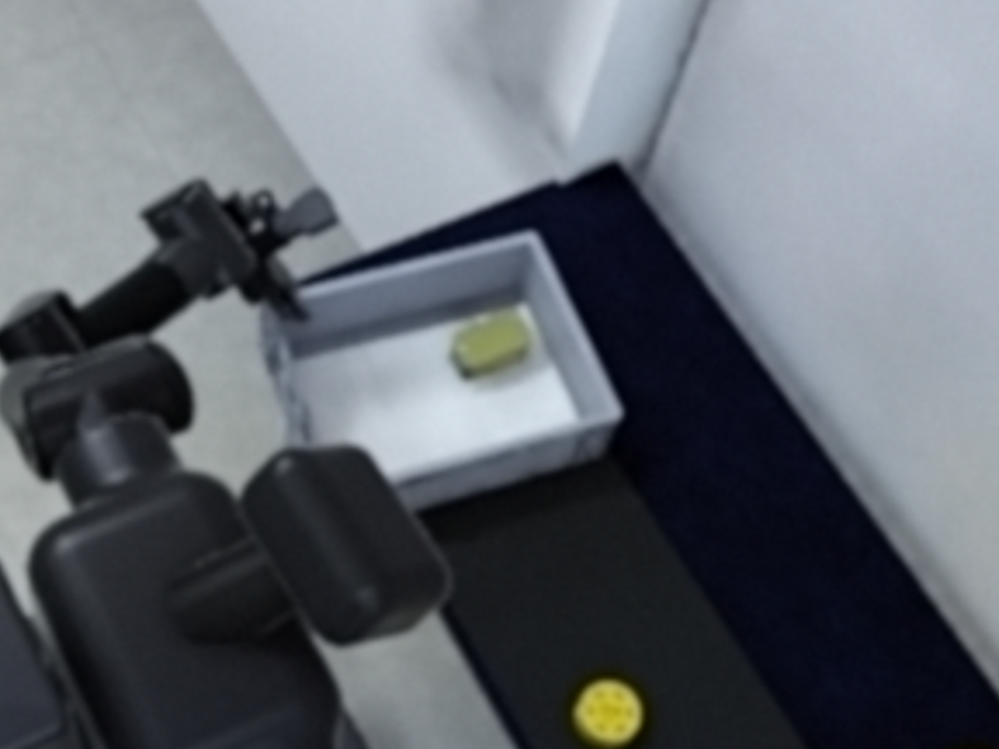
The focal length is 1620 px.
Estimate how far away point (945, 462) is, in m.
2.036
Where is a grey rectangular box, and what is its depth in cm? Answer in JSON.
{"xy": [518, 258], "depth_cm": 220.6}
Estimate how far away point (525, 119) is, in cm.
238.2
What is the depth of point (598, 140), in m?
2.320
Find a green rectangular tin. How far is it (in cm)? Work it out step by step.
Location: (473, 345)
Edge pixels: (451, 362), (530, 330)
Apparent size = sqrt((530 - 451)^2 + (362 - 330)^2) = 85 px
Physical size ≈ 11.6 cm
Distance from the camera = focal length * physical size / apparent size = 1620 * 11.6 / 85 = 221.1 cm
